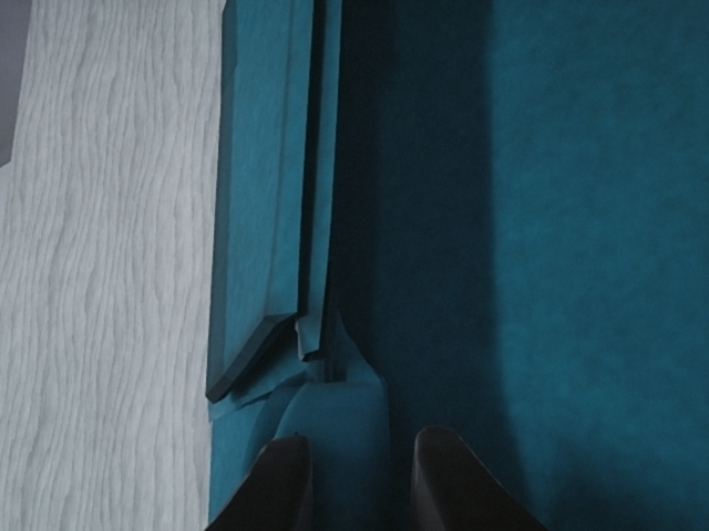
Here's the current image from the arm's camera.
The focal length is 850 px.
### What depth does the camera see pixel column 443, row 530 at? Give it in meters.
0.091 meters

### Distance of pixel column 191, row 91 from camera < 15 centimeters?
no

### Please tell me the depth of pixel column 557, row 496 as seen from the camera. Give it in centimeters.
13.9 centimeters

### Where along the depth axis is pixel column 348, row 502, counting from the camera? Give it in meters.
0.115 meters

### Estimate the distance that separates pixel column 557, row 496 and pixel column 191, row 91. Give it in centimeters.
15.7 centimeters

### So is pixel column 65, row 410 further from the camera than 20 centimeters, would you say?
yes

